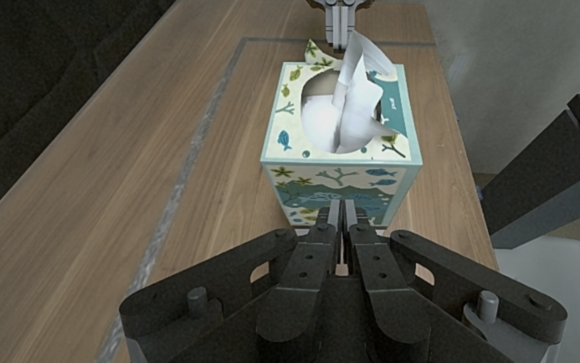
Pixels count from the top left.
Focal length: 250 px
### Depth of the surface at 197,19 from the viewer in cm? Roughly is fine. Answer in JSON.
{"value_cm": 72}

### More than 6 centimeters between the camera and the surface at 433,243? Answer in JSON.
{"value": true}

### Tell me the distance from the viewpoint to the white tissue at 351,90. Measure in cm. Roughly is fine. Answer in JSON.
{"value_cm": 13}

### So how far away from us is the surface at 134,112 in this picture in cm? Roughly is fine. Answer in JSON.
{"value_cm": 55}

